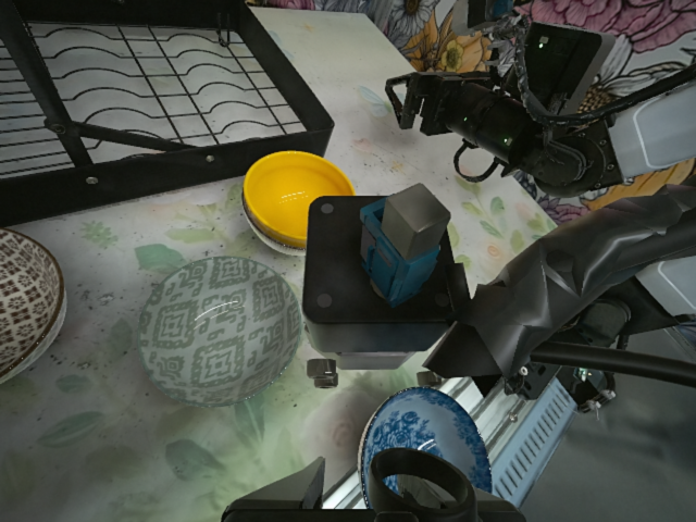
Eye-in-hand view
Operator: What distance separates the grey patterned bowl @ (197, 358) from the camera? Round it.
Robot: Somewhere near 25 centimetres.
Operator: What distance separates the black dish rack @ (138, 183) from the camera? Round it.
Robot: Somewhere near 27 centimetres.
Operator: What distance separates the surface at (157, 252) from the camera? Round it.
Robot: Somewhere near 29 centimetres.
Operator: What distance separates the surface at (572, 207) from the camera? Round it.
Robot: Somewhere near 60 centimetres.
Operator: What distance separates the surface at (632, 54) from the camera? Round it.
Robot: Somewhere near 46 centimetres.
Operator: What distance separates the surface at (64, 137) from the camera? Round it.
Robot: Somewhere near 21 centimetres.
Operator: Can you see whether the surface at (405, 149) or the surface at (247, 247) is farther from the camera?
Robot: The surface at (405, 149) is further.
